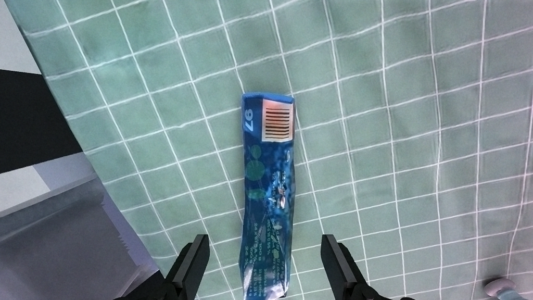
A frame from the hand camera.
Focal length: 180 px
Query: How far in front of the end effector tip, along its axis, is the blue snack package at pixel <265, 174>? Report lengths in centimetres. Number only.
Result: 4.0
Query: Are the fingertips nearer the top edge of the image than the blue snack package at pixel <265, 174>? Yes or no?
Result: no
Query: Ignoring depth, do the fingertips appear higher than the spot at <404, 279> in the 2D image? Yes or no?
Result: yes
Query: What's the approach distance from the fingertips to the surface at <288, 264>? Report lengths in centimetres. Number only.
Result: 3.1
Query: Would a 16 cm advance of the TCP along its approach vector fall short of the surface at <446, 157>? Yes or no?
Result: no
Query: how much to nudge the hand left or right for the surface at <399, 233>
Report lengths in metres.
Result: 0.171 right
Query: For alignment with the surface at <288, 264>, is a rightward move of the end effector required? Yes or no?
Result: yes
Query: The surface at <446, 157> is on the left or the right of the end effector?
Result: right
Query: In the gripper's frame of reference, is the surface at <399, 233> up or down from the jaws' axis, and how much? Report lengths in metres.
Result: 0.061 down
